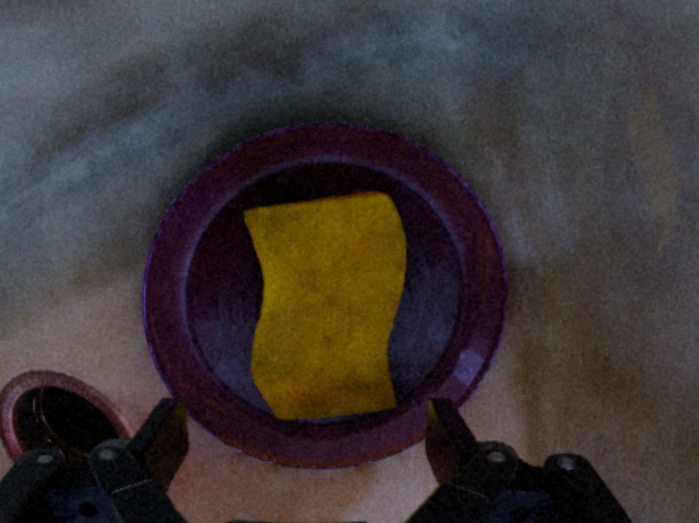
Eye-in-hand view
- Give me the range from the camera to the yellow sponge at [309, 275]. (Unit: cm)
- Approx. 20.2 cm.
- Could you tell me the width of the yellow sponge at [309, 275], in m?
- Approx. 0.067 m.
